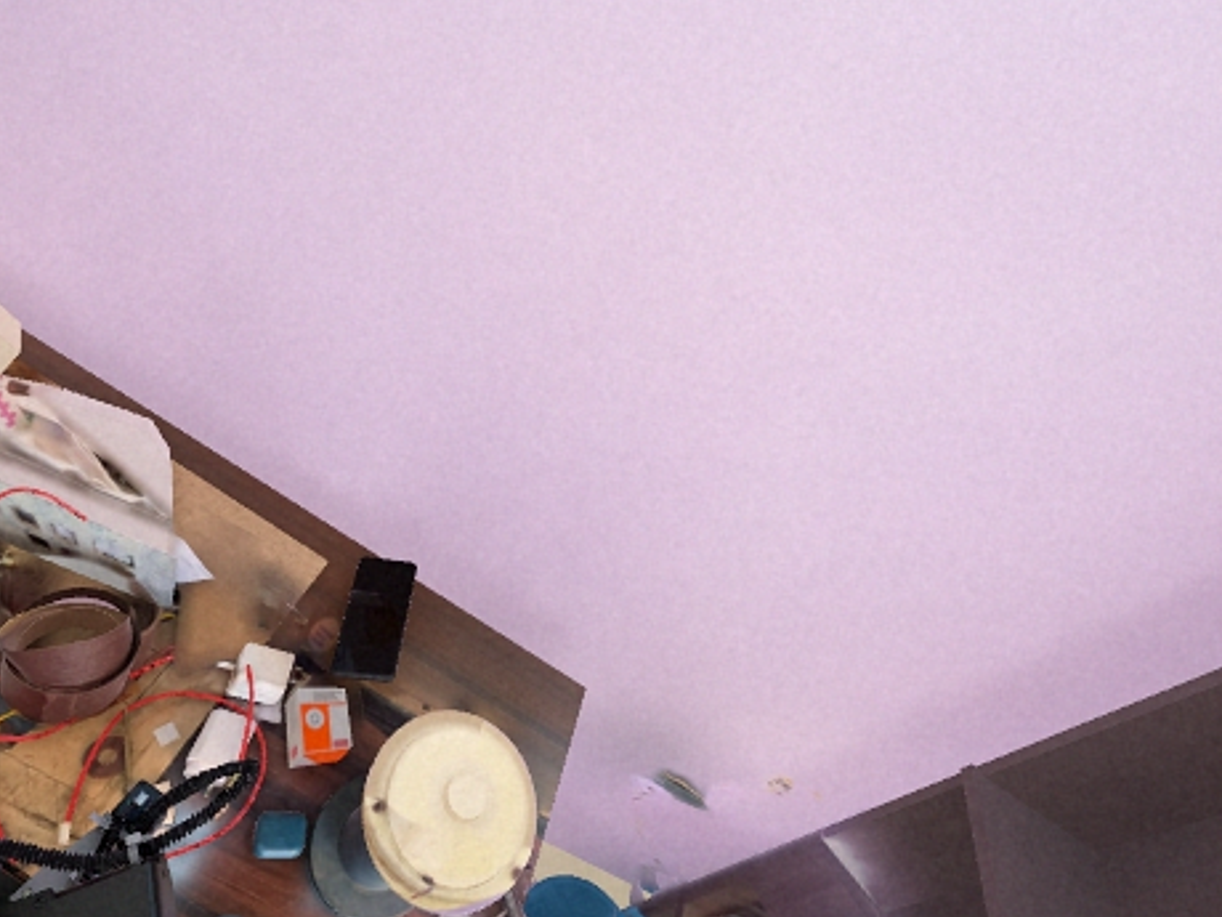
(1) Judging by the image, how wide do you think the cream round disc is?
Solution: 0.175 m
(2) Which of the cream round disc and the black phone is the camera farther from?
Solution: the black phone
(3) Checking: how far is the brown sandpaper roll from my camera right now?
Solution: 0.672 m
